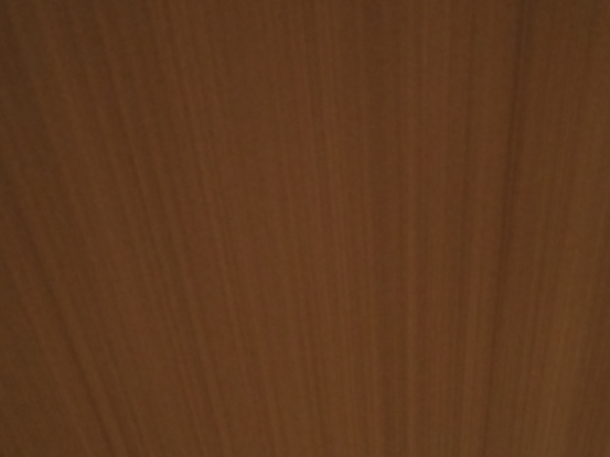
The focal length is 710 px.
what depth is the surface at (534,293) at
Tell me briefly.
37.1 cm from the camera.
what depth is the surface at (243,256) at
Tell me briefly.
31.8 cm from the camera.
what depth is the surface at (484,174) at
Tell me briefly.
32.2 cm from the camera.
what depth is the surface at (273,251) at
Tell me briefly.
32.0 cm from the camera.
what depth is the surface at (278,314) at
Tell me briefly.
34.1 cm from the camera.
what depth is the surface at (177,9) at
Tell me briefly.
25.4 cm from the camera.
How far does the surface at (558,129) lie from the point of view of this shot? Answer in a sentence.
It's about 31.8 cm away.
